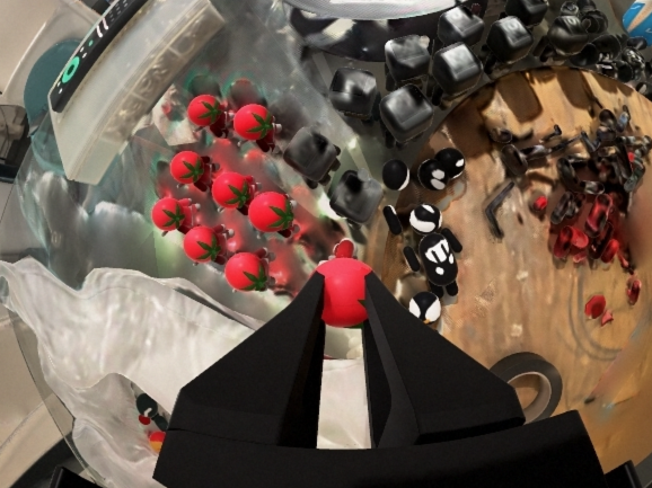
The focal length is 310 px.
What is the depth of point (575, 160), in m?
0.18
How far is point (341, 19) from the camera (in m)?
0.24
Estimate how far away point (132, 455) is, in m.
0.19
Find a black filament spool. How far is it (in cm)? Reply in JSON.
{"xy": [333, 5], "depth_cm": 18.2}
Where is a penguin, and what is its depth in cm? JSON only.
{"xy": [423, 223], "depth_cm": 18.2}
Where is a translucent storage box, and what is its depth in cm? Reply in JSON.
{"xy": [187, 12], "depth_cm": 21.8}
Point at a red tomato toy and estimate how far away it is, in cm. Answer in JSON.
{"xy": [336, 304], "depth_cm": 9.7}
